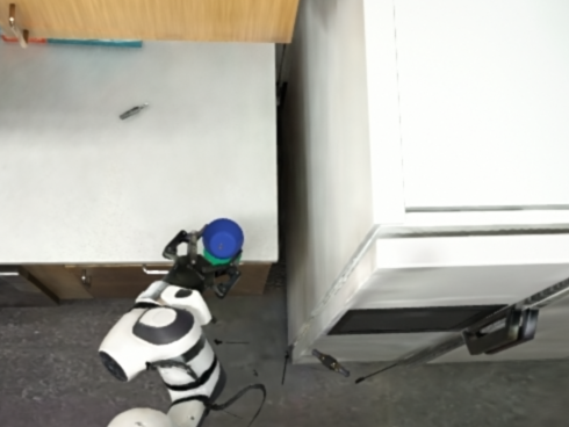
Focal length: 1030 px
1. Give an estimate of the distance between the spot at pixel x=281, y=101 and the blue cup @ x=224, y=226. A rough figure will do.
1.2m
2. Give an estimate of the distance between the spot at pixel x=81, y=197 and the refrigerator door @ x=470, y=261. A rough figure will do.
1.1m
3. Give an estimate of the distance between the spot at pixel x=307, y=34 and the spot at pixel x=530, y=384. A rough figure will do.
1.4m
4. Give an estimate of the distance between the spot at pixel x=359, y=98 and the spot at pixel x=29, y=65. A rough figure will do.
1.0m
